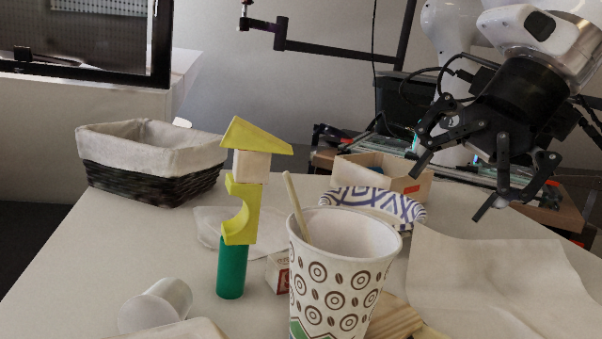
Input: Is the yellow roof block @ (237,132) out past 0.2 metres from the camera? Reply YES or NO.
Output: YES
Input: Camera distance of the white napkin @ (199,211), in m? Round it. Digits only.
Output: 0.55
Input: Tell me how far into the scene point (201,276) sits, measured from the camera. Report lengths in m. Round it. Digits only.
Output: 0.40
